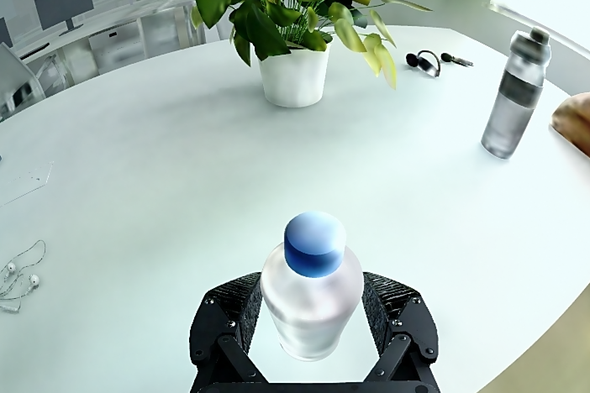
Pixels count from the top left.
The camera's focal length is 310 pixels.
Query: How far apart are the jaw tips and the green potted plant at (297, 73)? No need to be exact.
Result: about 0.44 meters
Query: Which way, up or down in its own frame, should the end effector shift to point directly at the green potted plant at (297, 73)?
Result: up
